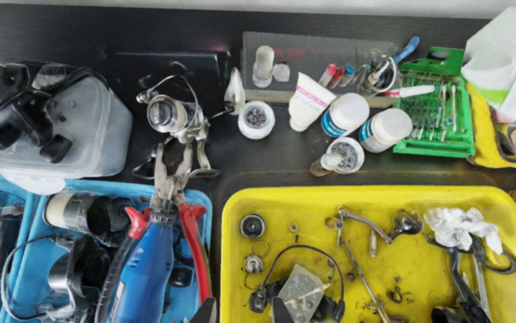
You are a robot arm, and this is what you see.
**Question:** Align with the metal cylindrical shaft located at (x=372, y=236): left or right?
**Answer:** right

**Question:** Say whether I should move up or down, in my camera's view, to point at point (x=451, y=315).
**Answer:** down

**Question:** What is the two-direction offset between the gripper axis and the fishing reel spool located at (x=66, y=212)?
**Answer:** 19.3 cm left; 3.0 cm down

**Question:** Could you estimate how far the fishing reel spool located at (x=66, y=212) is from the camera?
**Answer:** 24.9 cm

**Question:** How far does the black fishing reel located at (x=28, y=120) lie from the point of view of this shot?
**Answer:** 21.5 cm

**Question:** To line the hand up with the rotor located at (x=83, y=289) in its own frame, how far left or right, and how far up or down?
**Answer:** 17.6 cm left; 10.6 cm down

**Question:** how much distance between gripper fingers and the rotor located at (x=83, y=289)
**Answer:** 23.3 cm

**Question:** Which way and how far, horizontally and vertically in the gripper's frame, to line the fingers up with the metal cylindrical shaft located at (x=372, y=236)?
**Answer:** 15.6 cm right; 9.2 cm down

